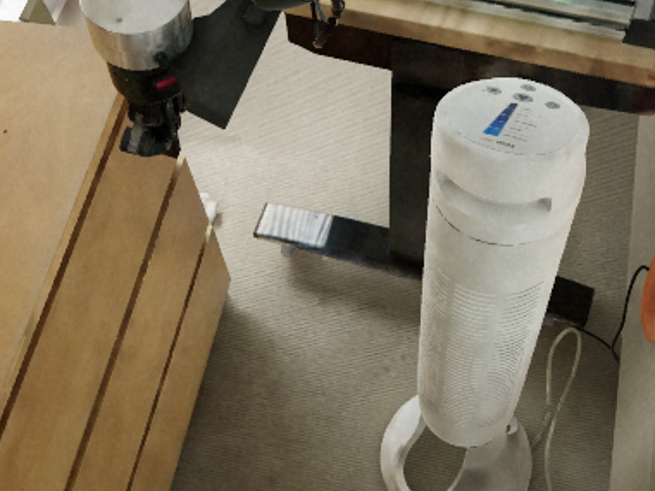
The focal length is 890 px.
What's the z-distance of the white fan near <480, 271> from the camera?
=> roughly 2.7ft
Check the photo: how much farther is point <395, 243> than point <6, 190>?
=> roughly 1.9ft
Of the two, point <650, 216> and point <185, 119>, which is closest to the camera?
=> point <650, 216>
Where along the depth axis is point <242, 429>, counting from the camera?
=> roughly 5.3ft
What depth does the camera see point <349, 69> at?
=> roughly 6.5ft
